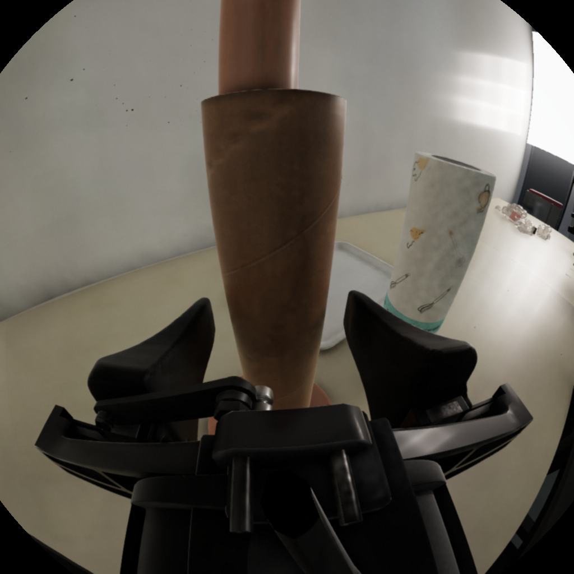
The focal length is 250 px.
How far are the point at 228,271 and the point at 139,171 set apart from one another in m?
0.422

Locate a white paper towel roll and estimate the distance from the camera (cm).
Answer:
(430, 263), 20.1 cm

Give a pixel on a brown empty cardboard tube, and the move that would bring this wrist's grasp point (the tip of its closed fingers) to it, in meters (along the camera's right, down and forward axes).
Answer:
[270, 153], offset (0.001, -0.048, -0.065)

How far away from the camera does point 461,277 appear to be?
20.4cm

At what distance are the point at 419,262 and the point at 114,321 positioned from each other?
0.442 meters

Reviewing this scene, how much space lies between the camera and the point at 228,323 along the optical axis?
0.350 meters

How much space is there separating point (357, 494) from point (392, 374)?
6.2 cm

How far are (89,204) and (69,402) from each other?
343 millimetres

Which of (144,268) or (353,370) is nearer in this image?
(353,370)

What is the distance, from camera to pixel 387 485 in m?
0.021

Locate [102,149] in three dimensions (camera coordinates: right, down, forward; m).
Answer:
(-0.325, -0.243, 0.301)

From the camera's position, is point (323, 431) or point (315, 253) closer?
point (323, 431)

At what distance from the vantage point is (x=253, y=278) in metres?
0.085

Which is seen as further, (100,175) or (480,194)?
(100,175)

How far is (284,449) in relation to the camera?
25 mm

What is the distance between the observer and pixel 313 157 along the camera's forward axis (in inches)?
2.44

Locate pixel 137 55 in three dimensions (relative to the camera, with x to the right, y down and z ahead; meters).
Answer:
(-0.257, -0.396, 0.230)

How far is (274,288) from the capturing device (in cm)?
8.7

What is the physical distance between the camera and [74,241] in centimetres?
35.4
